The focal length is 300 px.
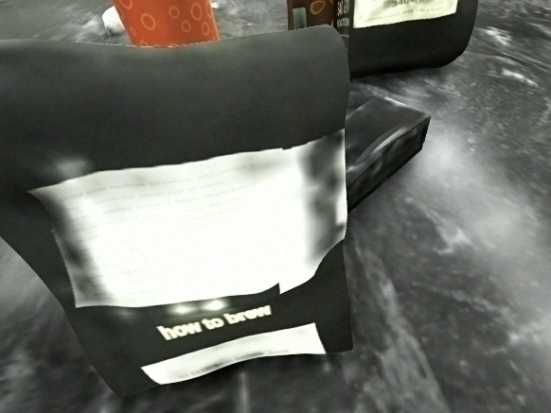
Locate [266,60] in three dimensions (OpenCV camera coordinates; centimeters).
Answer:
(-0.3, -4.2, 8.5)

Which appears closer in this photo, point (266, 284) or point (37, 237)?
point (37, 237)

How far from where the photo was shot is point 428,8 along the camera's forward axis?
0.263 m

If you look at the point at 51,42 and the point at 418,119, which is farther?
the point at 418,119

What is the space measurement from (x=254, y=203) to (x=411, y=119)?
0.165 meters

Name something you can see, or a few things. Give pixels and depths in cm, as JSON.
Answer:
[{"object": "small black bag", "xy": [220, 141], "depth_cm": 8.7}]

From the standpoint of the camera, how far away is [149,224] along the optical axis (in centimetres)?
9.8

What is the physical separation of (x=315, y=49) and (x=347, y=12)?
9.75 inches

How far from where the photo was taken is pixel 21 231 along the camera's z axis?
3.63 inches

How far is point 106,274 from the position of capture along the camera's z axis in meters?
0.108

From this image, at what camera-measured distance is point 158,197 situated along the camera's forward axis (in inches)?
3.63

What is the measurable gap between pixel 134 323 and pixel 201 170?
0.074m

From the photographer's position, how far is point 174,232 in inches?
4.02

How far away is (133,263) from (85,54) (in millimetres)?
67

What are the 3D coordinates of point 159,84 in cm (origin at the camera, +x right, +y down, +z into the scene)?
(-3.0, -3.1, 7.6)

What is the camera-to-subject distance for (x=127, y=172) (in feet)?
0.278

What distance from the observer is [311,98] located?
9.1 cm

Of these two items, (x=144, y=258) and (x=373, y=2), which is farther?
(x=373, y=2)
